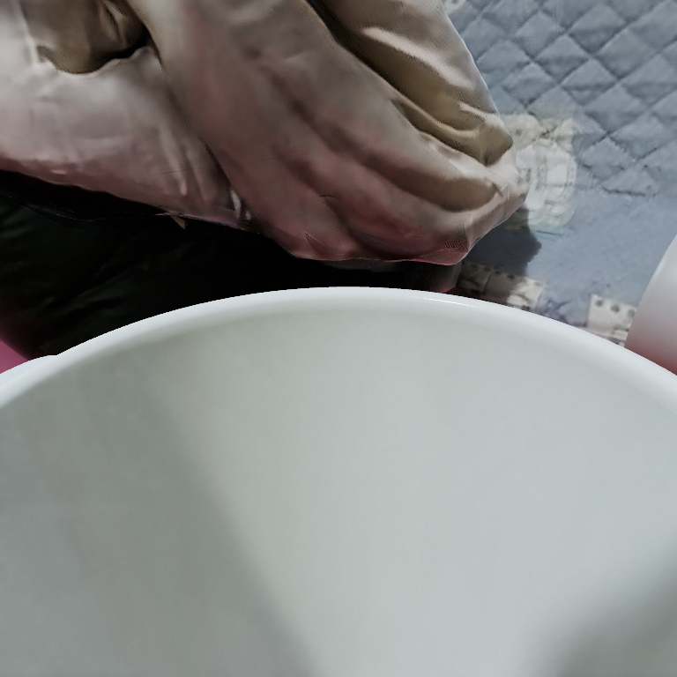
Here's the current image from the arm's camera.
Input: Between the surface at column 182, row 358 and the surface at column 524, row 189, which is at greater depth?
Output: The more distant is the surface at column 524, row 189.
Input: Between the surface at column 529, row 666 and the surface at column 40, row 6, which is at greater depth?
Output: The more distant is the surface at column 40, row 6.
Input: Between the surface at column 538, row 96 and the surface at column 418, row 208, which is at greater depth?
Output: The more distant is the surface at column 538, row 96.
